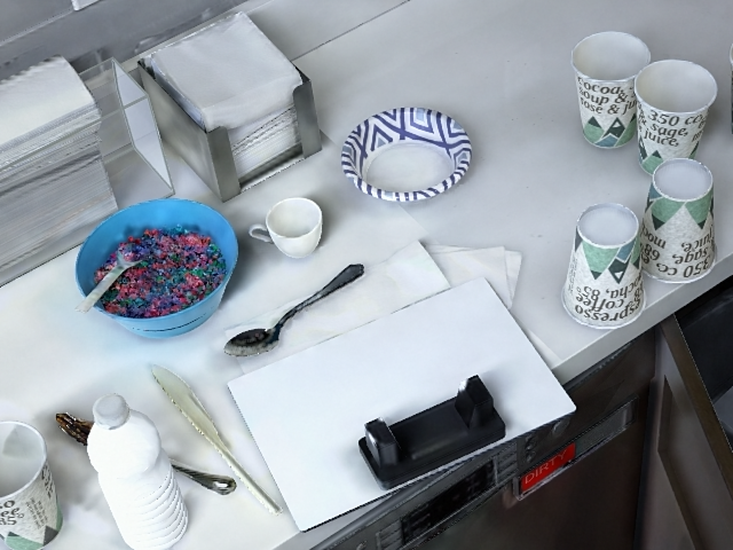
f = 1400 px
The 3D distance between the paper towel near x=471, y=266 and the blue bowl near x=94, y=245 comes to 0.41 metres.
The square napkin near x=242, y=73 and the patterned paper bowl near x=395, y=164 sit about 0.21 metres from each other.
As the crow flies, the small white cup near x=298, y=227 to the white board near x=322, y=469 is 0.32 metres.
